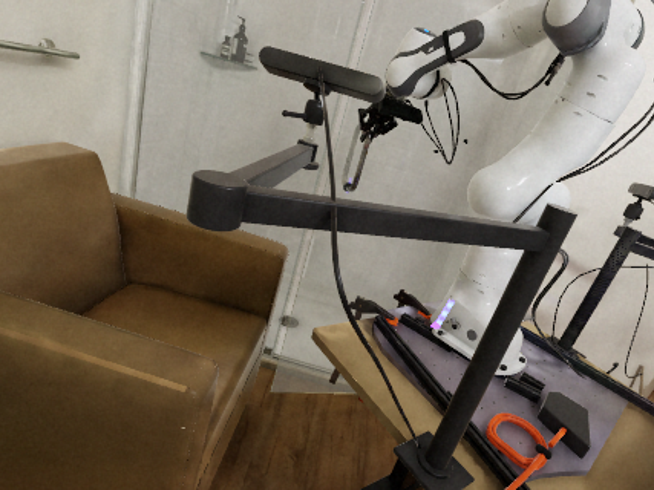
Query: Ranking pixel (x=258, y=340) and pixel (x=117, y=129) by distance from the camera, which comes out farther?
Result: Pixel (x=117, y=129)
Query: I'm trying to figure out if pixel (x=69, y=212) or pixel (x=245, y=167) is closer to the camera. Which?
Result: Pixel (x=245, y=167)
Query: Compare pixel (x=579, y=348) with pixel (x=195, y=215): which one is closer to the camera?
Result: Pixel (x=195, y=215)
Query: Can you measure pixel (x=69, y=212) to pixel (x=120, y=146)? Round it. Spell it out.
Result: Fifty-eight centimetres
